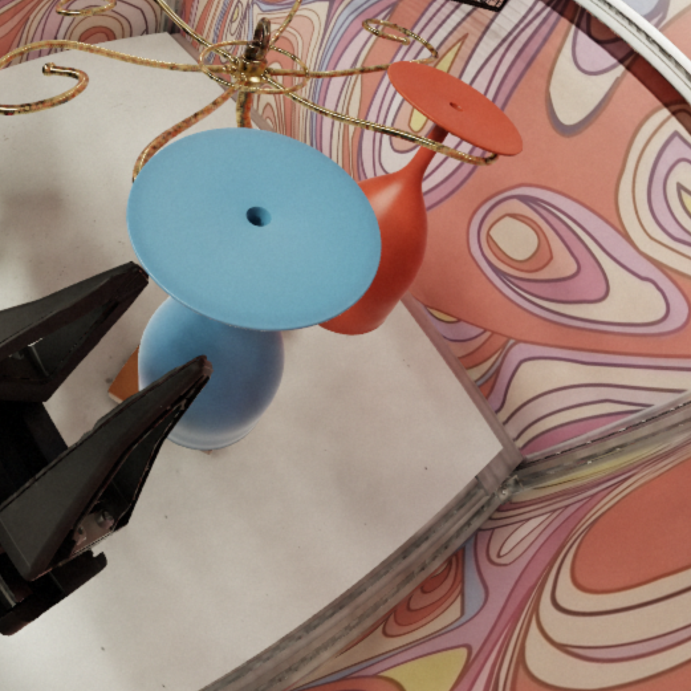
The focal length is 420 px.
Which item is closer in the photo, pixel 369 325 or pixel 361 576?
pixel 369 325

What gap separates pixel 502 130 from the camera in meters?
0.180

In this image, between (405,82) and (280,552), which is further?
(280,552)

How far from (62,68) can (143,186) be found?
0.271 ft

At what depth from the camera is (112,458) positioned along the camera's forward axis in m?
0.094

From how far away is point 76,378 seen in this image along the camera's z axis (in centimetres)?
36.7

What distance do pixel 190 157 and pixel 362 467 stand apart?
0.385m

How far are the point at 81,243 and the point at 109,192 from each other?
94 millimetres

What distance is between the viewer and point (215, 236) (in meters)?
0.105

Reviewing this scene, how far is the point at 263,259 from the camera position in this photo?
0.356ft

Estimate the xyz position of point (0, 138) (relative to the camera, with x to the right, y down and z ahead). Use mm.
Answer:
(-546, -347, 453)

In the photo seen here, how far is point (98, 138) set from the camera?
51.7 centimetres

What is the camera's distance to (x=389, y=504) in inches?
17.00

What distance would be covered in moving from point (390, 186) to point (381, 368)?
0.311 m

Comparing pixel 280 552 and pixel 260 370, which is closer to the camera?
pixel 260 370

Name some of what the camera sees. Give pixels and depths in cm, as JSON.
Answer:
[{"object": "wine glass rack", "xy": [253, 72], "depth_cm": 17.2}, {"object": "blue wine glass", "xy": [291, 265], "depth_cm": 11.1}]

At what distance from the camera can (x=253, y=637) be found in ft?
1.050

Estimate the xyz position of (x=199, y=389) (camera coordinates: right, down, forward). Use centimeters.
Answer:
(-4.5, 1.3, 12.4)
